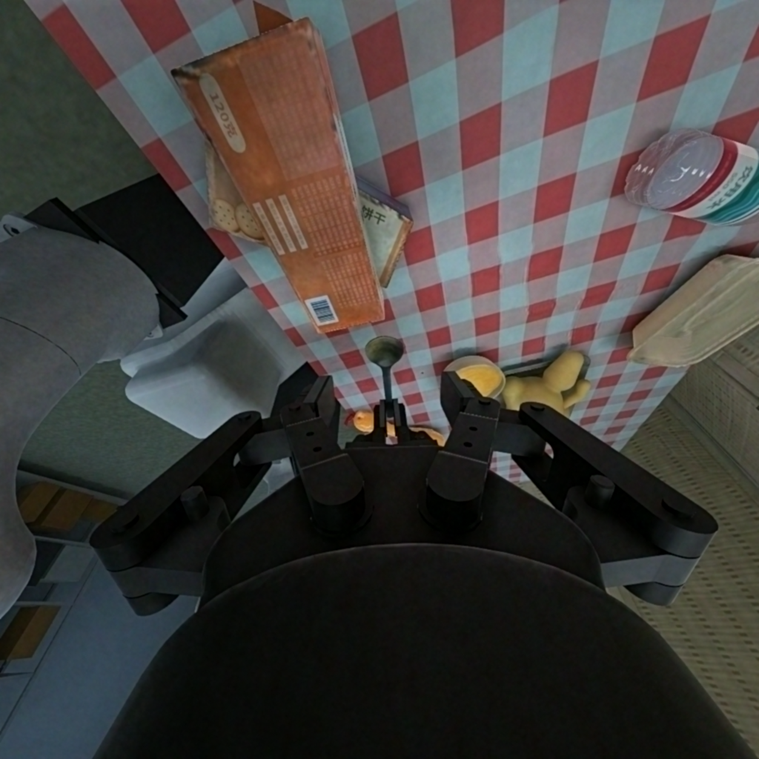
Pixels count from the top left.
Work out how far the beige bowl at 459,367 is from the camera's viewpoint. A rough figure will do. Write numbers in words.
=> forty-five centimetres
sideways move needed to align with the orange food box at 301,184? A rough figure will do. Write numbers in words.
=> left: seven centimetres
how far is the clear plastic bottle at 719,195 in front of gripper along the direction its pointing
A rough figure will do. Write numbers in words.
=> seventeen centimetres
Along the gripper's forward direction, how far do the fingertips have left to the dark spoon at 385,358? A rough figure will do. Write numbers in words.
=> nine centimetres
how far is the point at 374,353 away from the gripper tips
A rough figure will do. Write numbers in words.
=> nine centimetres
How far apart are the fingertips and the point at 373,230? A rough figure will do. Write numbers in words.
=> twenty-one centimetres
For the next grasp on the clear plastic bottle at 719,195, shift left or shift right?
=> right
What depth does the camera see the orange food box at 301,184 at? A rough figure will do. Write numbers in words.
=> twenty-two centimetres
